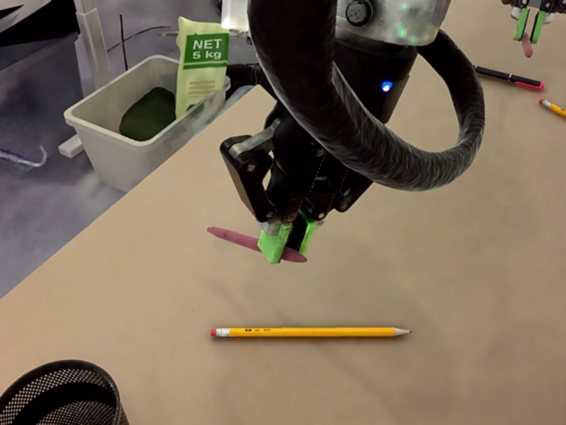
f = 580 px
(1) i need the depth for the yellow pencil at (216, 332)
Roughly is fine.
Solution: Approximately 52 cm
(2) How far does the camera sit from the dusty pink pen at (225, 234)? Roughly is fine.
Solution: Approximately 49 cm
(3) What's the depth to the black mesh pen holder at (40, 402)? Roughly is fine.
Solution: Approximately 41 cm
(4) Please tell me whether the black marker at (488, 72) or the spot at (521, 226) is farther from the camera.
Solution: The black marker at (488, 72)
(5) Are the camera and the spot at (391, 38) less than 20 cm apart? Answer yes or no.
Solution: No
(6) Please report the distance between the lens and the spot at (4, 324). Roughly is fine.
Solution: Approximately 54 cm
(7) From the viewpoint of this shot, is the spot at (262, 52) under 10 cm away? Answer yes or no.
Solution: No
(8) Camera-to-spot at (8, 178) range? Roughly is fine.
Solution: Approximately 209 cm
